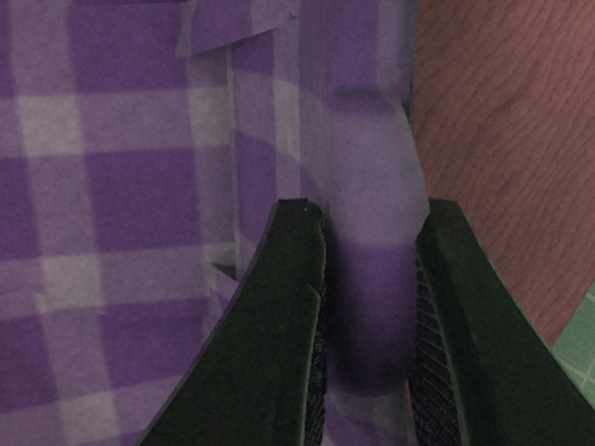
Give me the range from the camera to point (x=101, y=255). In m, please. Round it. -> about 0.19 m
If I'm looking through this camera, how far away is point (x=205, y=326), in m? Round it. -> about 0.20 m
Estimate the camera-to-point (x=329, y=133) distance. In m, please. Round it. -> about 0.10 m
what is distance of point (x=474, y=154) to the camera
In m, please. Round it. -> about 0.25 m
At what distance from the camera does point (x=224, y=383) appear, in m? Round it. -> about 0.07 m
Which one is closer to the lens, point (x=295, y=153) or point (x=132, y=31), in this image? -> point (x=295, y=153)
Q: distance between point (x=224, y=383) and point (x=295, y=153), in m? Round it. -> about 0.08 m
